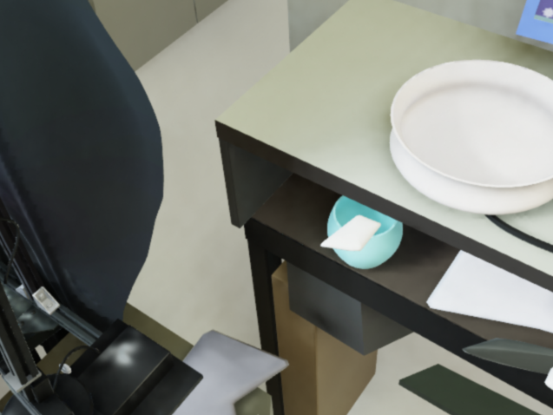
Question: How far is the spot at <97, 58> from where the picture was taken?
Answer: 28 in.

Question: what is distance of the white slab near <359, 225> to the camera
Answer: 31 in.

Question: Looking at this photo, what's the depth of the white round container near <521, 134>?
Answer: 35 in.

Question: Pick the nearer of the spot at <155, 37> and the spot at <529, 117>.
Answer: The spot at <529, 117>.

Question: Out of the spot at <383, 255> and the spot at <12, 400>, which one is the farther away?
Answer: The spot at <383, 255>.

Question: Depth reading at the spot at <24, 309>?
Answer: 40 in.

